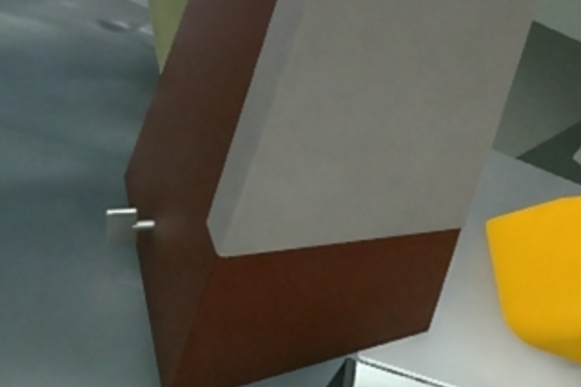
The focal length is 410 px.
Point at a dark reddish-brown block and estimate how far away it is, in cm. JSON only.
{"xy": [289, 119], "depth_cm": 9.4}
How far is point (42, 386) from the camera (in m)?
0.128
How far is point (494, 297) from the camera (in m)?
0.230
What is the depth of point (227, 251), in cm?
10.8
